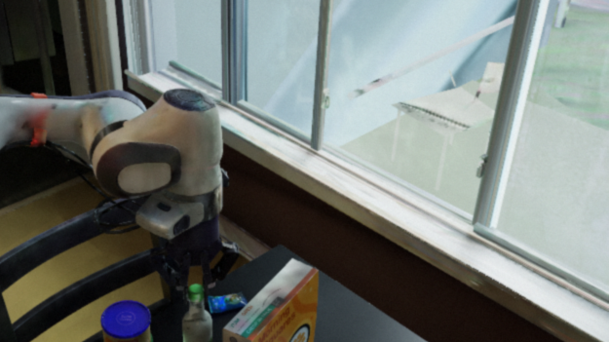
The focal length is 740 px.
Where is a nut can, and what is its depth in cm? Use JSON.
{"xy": [126, 323], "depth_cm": 129.8}
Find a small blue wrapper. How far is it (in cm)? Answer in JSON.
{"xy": [226, 304], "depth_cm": 150.2}
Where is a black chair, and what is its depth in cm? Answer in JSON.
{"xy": [78, 293], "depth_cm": 141.9}
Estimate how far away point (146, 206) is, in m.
1.021
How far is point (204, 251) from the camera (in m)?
1.097
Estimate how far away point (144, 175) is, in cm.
94.8
